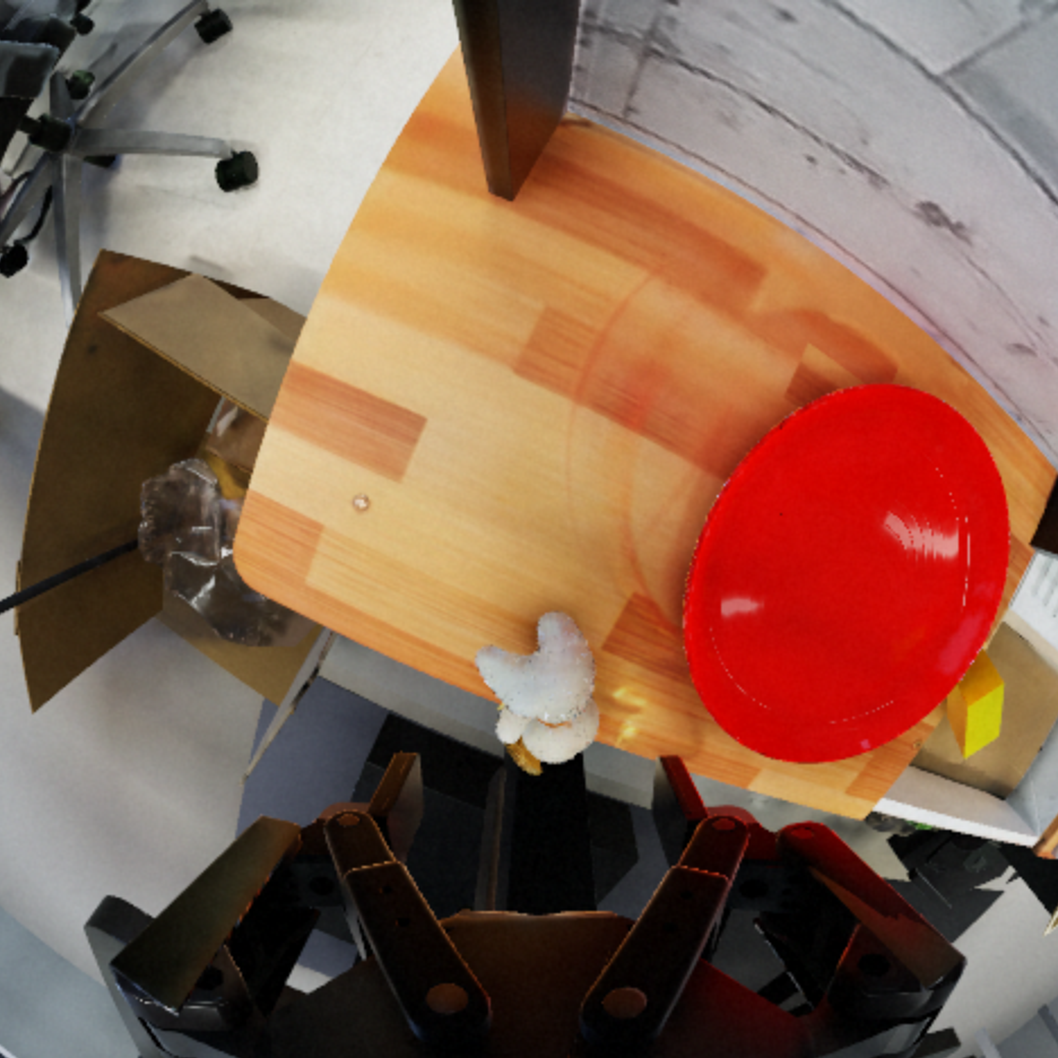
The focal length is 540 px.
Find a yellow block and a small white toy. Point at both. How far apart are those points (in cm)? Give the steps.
Yellow block: at (977, 722), depth ≈ 21.0 cm
Small white toy: at (561, 686), depth ≈ 19.6 cm
Difference across the image ≈ 22.8 cm
Depth difference = 21.0 − 19.6 = 1.4 cm
Distance = √(difference across the image² + depth difference²) = √(22.8² + 1.4²) = 22.8 cm
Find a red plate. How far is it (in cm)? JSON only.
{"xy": [792, 552], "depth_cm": 21.8}
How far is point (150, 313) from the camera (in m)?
0.418
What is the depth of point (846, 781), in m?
0.261
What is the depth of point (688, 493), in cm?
21.6
